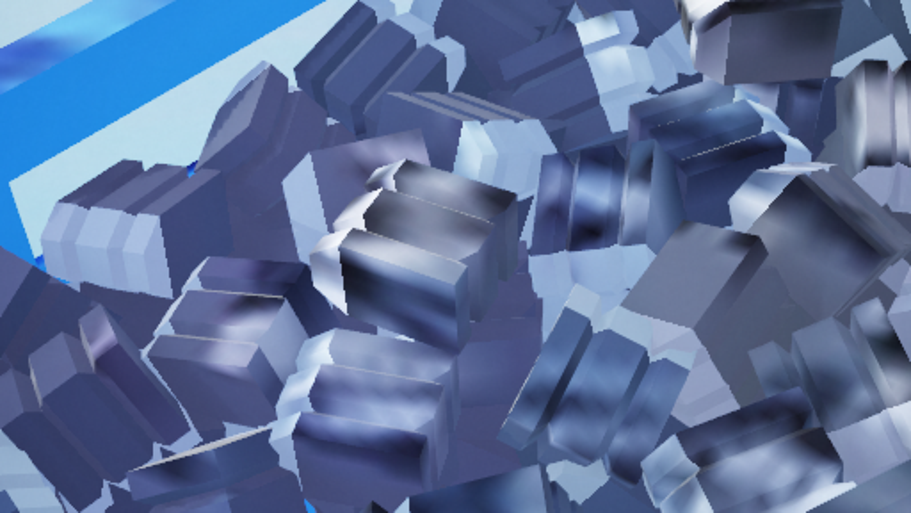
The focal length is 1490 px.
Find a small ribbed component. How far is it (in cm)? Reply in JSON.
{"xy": [443, 278], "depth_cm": 18.9}
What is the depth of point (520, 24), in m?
0.25
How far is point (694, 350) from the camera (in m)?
0.20
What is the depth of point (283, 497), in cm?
19.3
